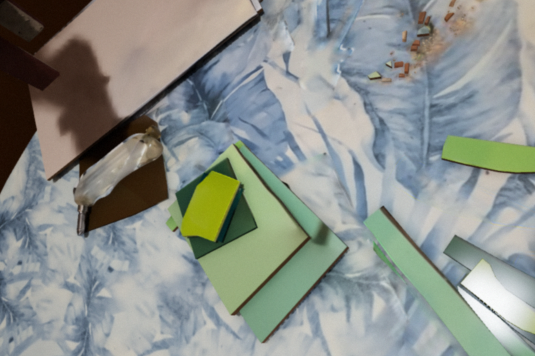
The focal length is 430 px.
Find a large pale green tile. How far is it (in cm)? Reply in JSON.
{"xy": [240, 275], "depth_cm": 38.8}
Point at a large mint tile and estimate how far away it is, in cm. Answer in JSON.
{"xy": [263, 326], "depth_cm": 37.8}
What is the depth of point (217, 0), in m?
0.479
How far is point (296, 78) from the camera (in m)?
0.429
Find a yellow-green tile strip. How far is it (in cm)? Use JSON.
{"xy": [487, 292], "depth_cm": 31.0}
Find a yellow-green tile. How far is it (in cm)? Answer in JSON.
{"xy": [212, 212], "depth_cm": 40.0}
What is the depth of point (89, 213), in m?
0.517
